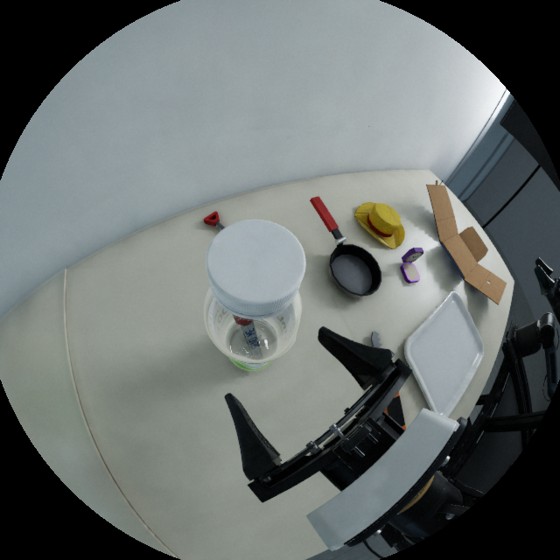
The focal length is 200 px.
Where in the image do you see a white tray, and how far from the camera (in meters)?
(448, 373), 0.282 meters

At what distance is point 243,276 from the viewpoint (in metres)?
0.072

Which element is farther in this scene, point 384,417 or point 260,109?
point 260,109

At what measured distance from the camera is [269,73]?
0.199 m

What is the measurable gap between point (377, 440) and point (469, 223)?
94.4 cm

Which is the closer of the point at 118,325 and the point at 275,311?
the point at 275,311

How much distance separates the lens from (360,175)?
20.78 inches

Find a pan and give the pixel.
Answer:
(354, 272)

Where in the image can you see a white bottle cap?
[267, 262]

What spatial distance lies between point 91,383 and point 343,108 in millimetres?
695

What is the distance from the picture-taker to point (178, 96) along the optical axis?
17.7cm

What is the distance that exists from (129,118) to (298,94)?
276mm

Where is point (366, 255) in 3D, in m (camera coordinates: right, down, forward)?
(0.162, -0.047, 0.359)

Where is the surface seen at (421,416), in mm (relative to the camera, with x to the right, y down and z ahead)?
(65, 62, 63)

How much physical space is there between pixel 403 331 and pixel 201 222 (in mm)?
428

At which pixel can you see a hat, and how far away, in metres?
[381, 223], 0.385 metres

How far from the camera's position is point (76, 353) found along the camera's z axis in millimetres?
210

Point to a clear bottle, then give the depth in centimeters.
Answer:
(246, 339), 10.2 centimeters

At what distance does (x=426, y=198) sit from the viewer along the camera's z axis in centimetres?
56.1

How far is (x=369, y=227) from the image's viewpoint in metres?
0.417

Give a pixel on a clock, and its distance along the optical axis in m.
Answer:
(413,276), 0.365 m

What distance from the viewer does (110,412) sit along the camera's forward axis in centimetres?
18.6

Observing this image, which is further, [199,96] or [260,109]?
[260,109]
